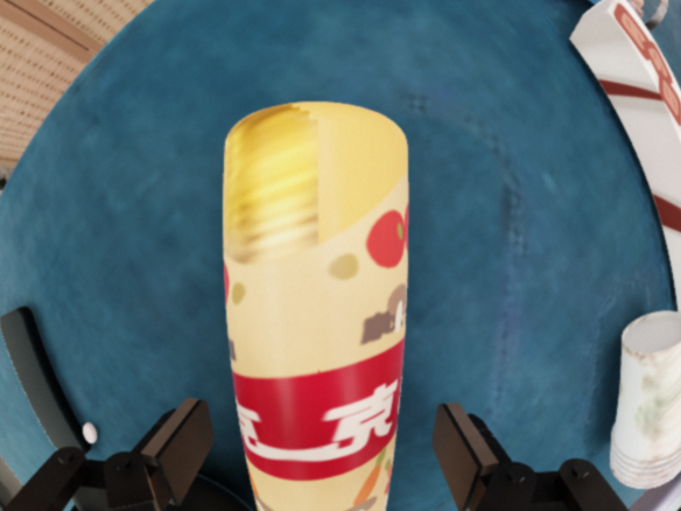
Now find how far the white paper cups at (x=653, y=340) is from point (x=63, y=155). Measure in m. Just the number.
0.372
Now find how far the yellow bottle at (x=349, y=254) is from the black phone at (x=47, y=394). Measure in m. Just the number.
0.230
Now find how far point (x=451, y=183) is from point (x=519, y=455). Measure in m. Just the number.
0.175
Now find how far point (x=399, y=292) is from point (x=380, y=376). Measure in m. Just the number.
0.024
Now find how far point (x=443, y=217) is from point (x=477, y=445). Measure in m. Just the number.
0.092
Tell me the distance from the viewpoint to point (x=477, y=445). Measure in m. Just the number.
0.069
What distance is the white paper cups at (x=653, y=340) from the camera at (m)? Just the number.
0.110
